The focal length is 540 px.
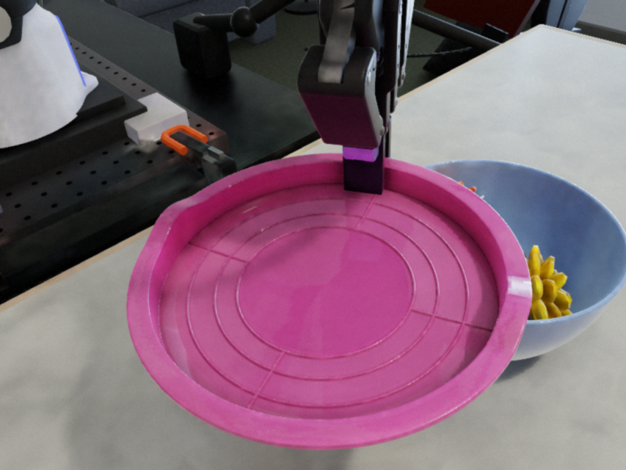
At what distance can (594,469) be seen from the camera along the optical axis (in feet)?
0.96

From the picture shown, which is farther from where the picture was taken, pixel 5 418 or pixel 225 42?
pixel 225 42

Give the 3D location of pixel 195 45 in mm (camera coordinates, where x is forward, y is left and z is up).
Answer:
(699, 154, 248)

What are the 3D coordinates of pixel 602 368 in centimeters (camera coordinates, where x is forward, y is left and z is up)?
(34.0, -17.9, -8.2)

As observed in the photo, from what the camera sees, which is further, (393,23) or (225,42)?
(225,42)

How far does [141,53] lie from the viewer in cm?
81.4

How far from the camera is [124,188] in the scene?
517 mm

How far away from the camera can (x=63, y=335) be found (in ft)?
1.23

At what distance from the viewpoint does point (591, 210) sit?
13.80 inches

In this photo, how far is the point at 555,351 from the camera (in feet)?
1.15

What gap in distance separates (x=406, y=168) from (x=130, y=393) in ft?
0.72

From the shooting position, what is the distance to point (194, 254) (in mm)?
274

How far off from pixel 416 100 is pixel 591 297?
338 millimetres

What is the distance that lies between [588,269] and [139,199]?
0.38m

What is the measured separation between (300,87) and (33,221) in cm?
36.0

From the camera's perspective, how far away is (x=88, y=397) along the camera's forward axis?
33.5cm
